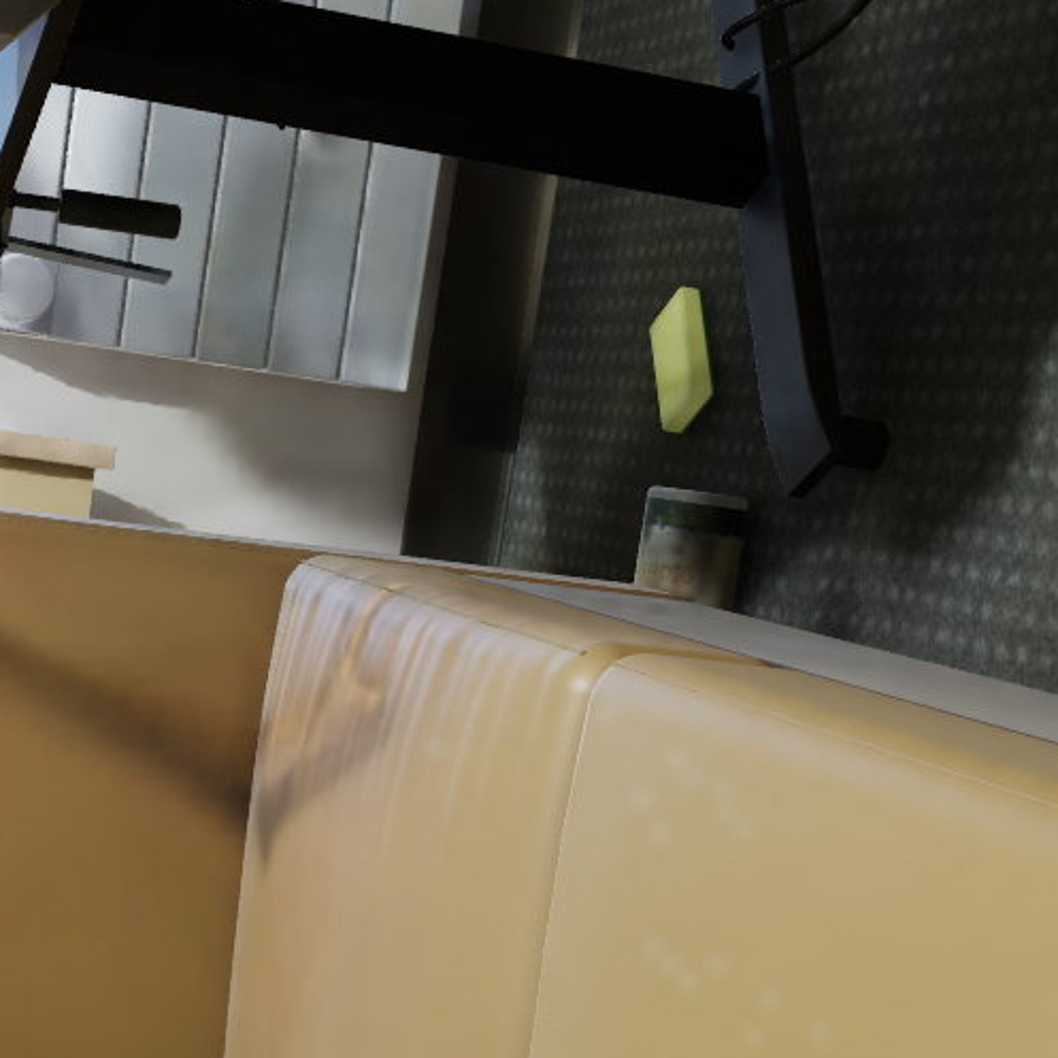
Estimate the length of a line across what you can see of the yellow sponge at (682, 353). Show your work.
Actual span ~ 12.2 cm
Edges: (675, 293), (691, 425)
Span in the image = sqrt((691 - 675)**2 + (425 - 293)**2) = 133 px
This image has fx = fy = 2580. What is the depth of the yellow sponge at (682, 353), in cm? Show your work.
Distance from the camera = focal length * actual span / span in the image = 2580 * 12.2 / 133 = 236.7 cm
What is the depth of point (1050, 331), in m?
1.79
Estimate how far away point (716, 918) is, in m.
1.20
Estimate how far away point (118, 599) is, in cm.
194.6
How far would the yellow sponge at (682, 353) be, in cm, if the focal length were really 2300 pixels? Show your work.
Distance from the camera = focal length * actual span / span in the image = 2300 * 12.2 / 133 = 211.0 cm
